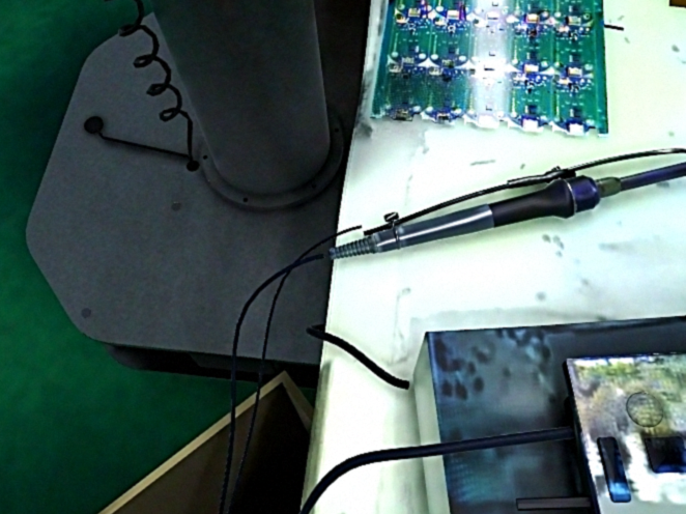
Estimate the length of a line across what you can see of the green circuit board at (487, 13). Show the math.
Physical span ≈ 14.2 cm
Edge pixels: (387, 5), (604, 24)
Span in pixels = √((604 - 387)² + (24 - 5)²) = 218 px
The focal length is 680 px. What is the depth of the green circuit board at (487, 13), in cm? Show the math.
Distance from the camera = focal length × physical span / span in pixels = 680 × 14.2 / 218 = 44.3 cm
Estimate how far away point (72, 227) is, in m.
0.901
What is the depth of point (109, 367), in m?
1.201
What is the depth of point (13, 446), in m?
1.153
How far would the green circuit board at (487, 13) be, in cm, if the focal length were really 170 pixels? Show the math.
Distance from the camera = focal length × physical span / span in pixels = 170 × 14.2 / 218 = 11.1 cm
